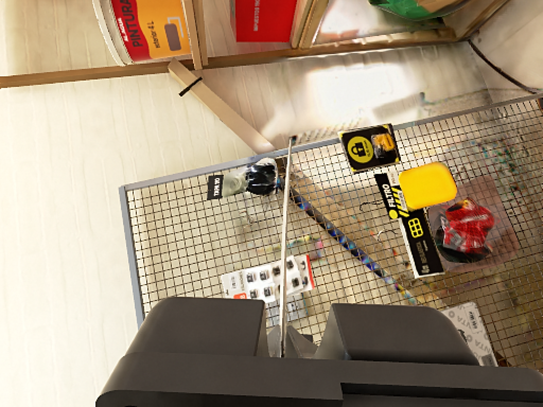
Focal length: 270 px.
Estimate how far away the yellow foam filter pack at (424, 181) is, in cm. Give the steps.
Actual size: about 23.2 cm
Edge pixels: (382, 198), (450, 172)
Size in pixels = sqrt((450 - 382)^2 + (198 - 172)^2) = 73 px
Depth = focal length * actual size / size in pixels = 270 * 23.2 / 73 = 85.8 cm
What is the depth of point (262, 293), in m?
0.723
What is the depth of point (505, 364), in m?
0.839
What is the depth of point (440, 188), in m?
0.812
